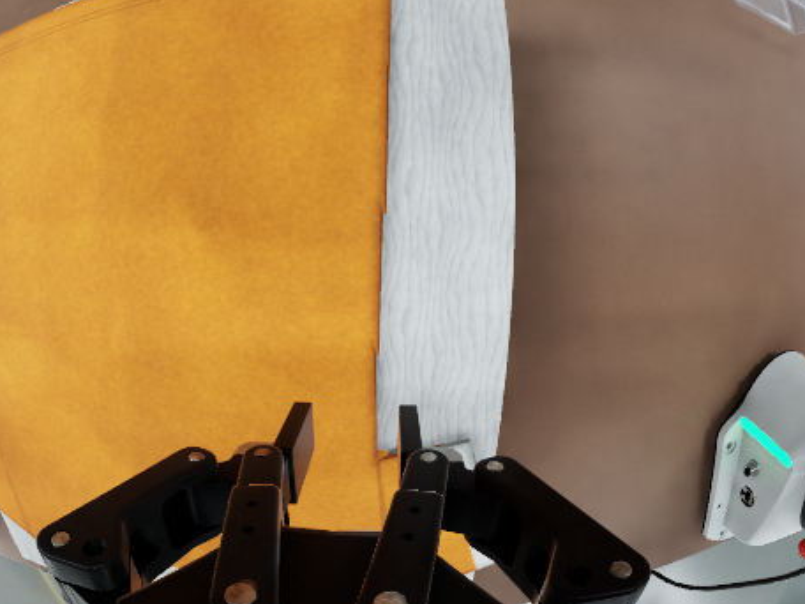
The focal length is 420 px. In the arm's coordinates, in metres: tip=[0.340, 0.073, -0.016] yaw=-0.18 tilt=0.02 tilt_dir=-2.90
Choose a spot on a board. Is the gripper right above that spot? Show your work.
Board: at (461, 258)
Where the gripper would land: (361, 387)
Offset right in the picture ~ 0.046 m
Offset up in the picture ~ 0.061 m
Picture right, in the arm's axes = (cos(yaw), sin(yaw)) = (cos(-0.18), sin(-0.18)) = (0.984, -0.179)
Picture up, in the arm's axes = (-sin(yaw), cos(yaw)) = (0.179, 0.984)
Move = offset right * picture right + offset up * picture up = 0.046 * (0.984, -0.179) + 0.061 * (0.179, 0.984) = (0.056, 0.052) m
Goal = tip + move = (0.340, 0.073) + (0.056, 0.052) = (0.396, 0.125) m
Length of the move = sqrt(0.056**2 + 0.052**2) = 0.076 m
Lined up (within 0.02 m)? 0.076 >= 0.02, so no
